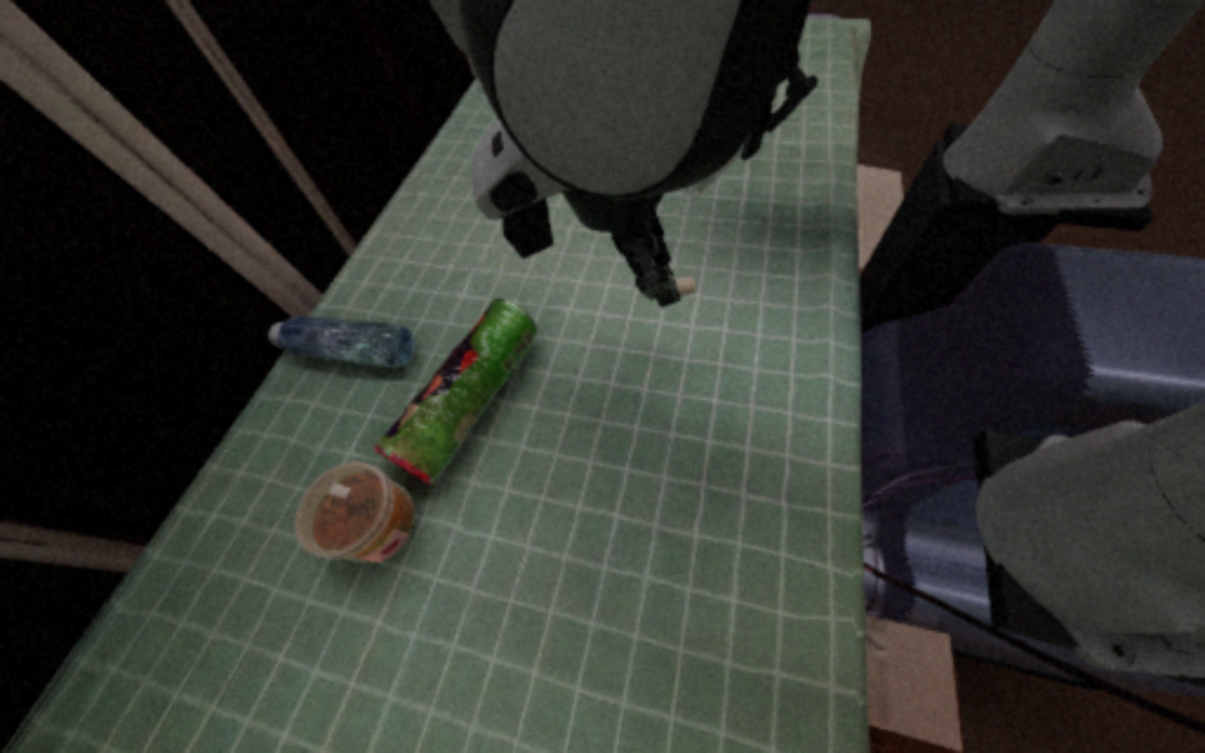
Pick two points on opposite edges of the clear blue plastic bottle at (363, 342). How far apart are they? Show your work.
True size ≈ 16.0 cm
Endpoints: (278, 333), (413, 348)
Apparent size = √((413 - 278)² + (348 - 333)²) = 136 px
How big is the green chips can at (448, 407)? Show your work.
True size ≈ 19.6 cm
Endpoints: (406, 460), (524, 313)
Apparent size = √((524 - 406)² + (460 - 313)²) = 189 px
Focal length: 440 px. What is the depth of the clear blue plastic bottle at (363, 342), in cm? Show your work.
Distance = focal length × true size / apparent size = 440 × 16.0 / 136 = 51.8 cm
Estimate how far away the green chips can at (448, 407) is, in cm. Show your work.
Distance = focal length × true size / apparent size = 440 × 19.6 / 189 = 45.6 cm
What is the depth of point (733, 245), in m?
0.595
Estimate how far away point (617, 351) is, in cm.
53.0
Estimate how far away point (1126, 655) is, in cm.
32.8
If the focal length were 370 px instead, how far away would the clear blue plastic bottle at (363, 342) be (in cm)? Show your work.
Distance = focal length × true size / apparent size = 370 × 16.0 / 136 = 43.5 cm
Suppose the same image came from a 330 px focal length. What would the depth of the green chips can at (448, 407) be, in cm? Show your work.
Distance = focal length × true size / apparent size = 330 × 19.6 / 189 = 34.2 cm
